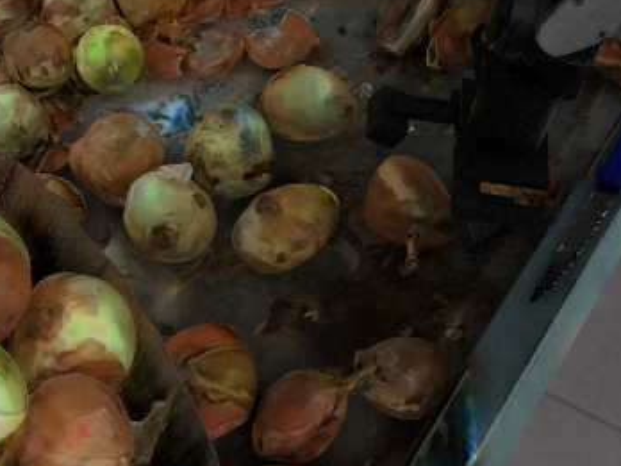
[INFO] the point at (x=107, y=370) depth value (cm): 79.0
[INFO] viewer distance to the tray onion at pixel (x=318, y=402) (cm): 96.3
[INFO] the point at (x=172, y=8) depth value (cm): 122.5
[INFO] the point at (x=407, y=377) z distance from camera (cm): 97.5
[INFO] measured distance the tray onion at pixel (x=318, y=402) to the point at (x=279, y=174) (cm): 28.5
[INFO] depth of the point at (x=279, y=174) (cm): 116.1
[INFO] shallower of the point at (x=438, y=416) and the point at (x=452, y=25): point at (x=438, y=416)
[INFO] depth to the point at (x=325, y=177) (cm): 115.5
